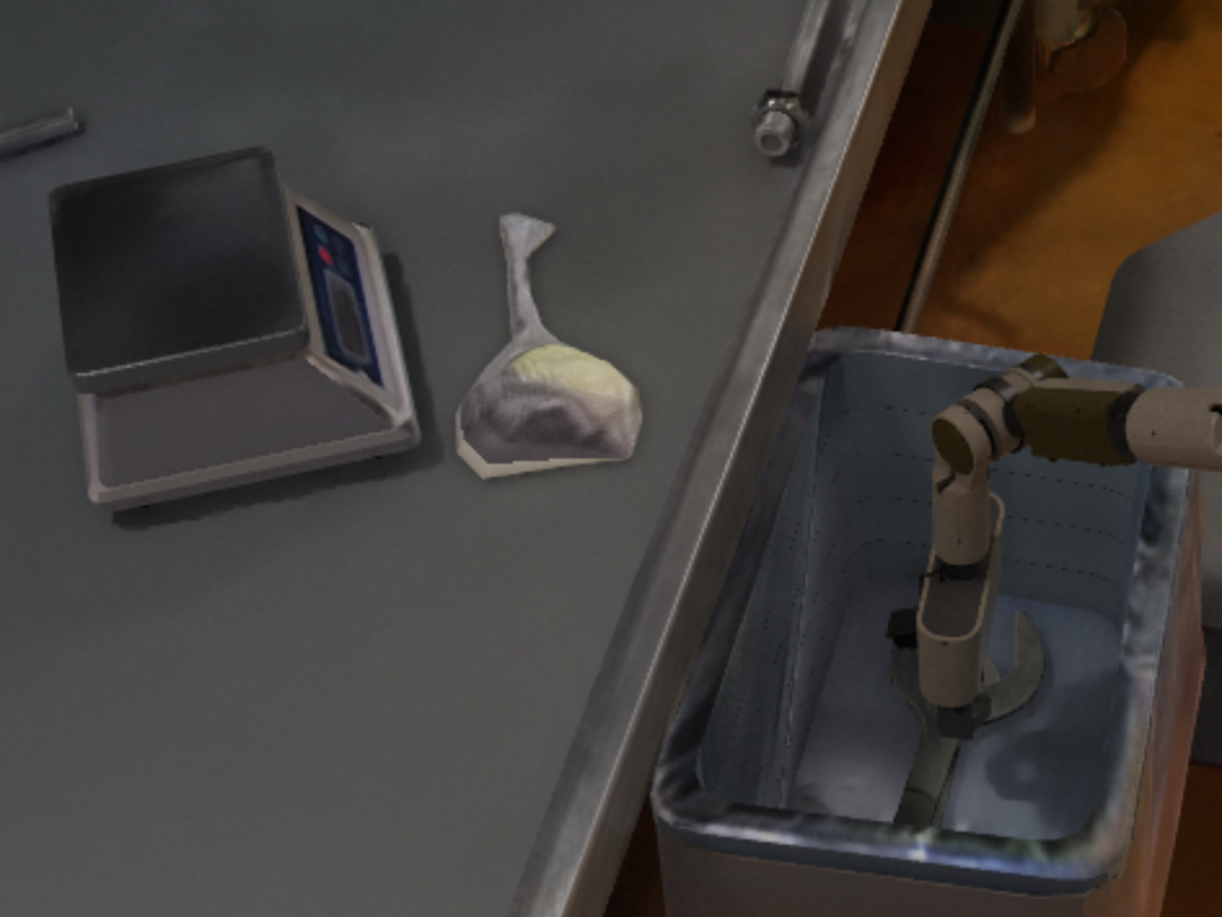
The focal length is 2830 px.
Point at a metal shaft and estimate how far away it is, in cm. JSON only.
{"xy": [785, 104], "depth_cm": 228.0}
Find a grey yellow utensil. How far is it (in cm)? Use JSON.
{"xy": [557, 413], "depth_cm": 210.8}
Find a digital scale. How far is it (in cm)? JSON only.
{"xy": [208, 356], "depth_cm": 199.9}
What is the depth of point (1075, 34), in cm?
358.6
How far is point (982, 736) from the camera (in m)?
2.38
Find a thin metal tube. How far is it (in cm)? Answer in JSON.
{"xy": [66, 120], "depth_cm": 234.7}
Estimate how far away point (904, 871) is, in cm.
200.6
